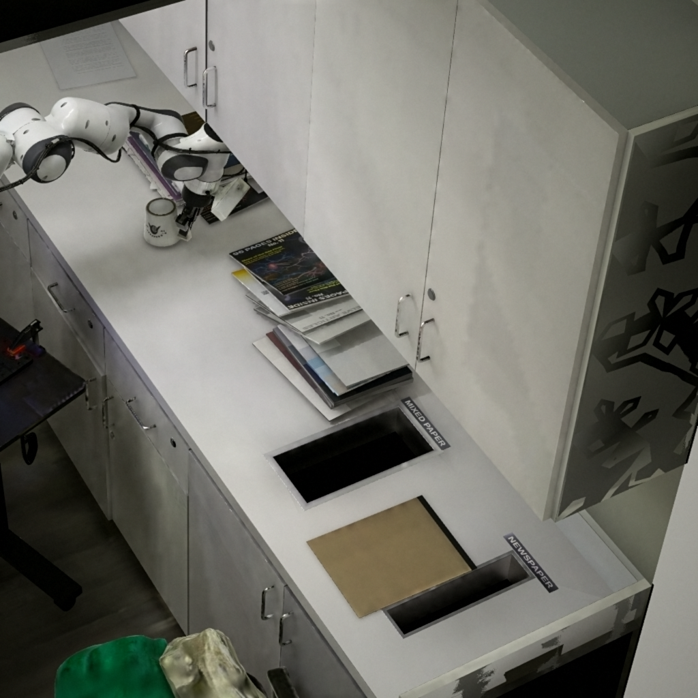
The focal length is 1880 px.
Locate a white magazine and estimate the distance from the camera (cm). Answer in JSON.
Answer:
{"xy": [338, 412], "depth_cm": 427.4}

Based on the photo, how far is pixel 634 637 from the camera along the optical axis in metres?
3.987

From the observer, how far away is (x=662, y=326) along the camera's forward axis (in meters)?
3.256

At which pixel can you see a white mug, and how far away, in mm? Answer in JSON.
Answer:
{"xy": [162, 231], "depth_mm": 4624}

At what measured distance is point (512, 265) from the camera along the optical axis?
3245 millimetres

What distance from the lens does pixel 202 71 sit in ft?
13.665

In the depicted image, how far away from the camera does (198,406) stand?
4280 millimetres

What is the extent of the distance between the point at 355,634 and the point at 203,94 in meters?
1.226

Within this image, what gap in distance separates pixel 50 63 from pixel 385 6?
2041 millimetres

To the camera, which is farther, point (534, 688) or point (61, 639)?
point (61, 639)

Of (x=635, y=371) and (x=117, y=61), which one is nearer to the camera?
(x=635, y=371)

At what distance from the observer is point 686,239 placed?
3118 mm

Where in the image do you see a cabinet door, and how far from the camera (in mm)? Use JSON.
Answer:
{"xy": [502, 249], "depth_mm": 3259}

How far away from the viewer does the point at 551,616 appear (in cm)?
391.1

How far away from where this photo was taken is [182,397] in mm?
4297

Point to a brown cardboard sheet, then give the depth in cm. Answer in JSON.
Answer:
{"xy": [399, 544], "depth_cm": 402.3}

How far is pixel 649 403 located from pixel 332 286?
4.148 feet

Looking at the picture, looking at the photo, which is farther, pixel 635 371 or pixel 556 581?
pixel 556 581

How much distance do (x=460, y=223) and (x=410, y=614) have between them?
99.0 centimetres

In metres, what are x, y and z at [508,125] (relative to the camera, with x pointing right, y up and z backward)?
(0.264, 0.369, -3.101)

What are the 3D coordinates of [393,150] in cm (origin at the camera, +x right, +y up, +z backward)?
(8.3, 36.8, -349.3)
